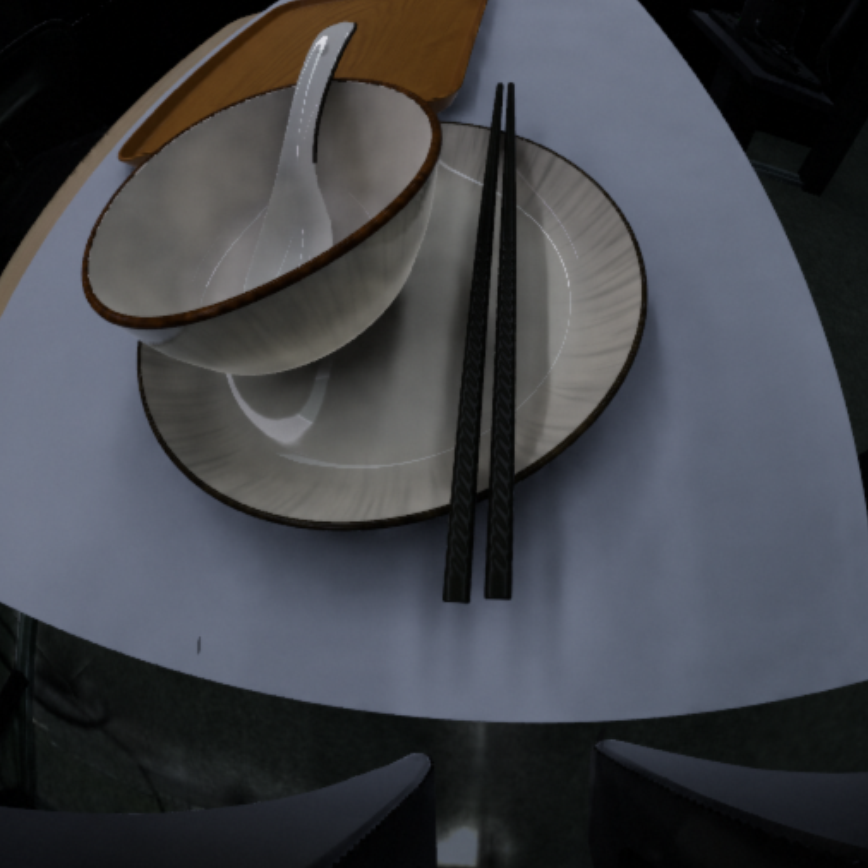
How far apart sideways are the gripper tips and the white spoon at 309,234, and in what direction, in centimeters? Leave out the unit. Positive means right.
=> -7.0
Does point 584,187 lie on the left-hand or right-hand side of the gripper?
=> right
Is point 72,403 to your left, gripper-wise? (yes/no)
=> Yes.
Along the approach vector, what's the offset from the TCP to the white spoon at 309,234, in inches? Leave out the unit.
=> 3.1
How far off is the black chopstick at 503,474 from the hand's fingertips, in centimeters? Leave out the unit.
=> 6.9
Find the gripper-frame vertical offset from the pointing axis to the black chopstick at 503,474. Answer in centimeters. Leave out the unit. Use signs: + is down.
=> -4.9
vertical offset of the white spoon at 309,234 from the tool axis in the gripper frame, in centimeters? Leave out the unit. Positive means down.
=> -13.9
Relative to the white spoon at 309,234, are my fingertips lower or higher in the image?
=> Lower.
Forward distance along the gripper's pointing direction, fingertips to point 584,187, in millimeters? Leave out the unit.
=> 89
